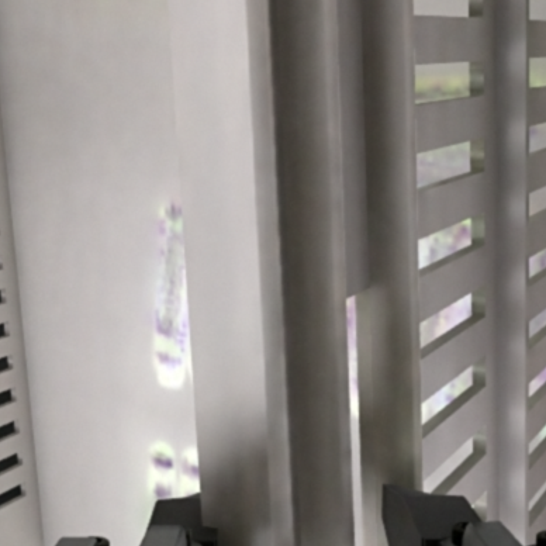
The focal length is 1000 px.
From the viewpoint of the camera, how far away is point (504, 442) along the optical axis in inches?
11.73

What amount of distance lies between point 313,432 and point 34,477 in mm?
471

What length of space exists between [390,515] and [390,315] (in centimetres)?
4.2

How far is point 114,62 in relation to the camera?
0.53 meters

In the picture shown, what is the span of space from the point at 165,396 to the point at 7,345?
109mm

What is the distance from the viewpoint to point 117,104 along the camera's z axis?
1.759 ft

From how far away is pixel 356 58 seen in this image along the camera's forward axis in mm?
205

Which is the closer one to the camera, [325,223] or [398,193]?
[325,223]

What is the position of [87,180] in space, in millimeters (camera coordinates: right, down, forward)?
(-103, -51, 558)

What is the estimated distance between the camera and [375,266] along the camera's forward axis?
215 mm

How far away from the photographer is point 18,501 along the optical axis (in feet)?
2.02

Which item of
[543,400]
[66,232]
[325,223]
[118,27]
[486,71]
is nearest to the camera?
[325,223]

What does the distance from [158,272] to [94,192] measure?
5.9 cm

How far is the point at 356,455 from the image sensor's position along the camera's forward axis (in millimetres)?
500

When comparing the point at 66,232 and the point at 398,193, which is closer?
the point at 398,193

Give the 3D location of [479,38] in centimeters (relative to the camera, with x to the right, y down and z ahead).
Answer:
(5.4, -6.2, 26.4)

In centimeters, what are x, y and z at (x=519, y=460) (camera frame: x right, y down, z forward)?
(7.3, 5.5, 29.7)

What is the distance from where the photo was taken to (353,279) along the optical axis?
0.21m

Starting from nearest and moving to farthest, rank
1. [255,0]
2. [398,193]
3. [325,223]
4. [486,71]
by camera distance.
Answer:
1. [255,0]
2. [325,223]
3. [398,193]
4. [486,71]

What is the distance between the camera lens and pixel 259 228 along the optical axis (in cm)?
15.9

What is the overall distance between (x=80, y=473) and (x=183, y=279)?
15.3 centimetres

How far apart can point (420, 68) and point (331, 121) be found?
279 mm

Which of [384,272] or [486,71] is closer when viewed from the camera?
[384,272]
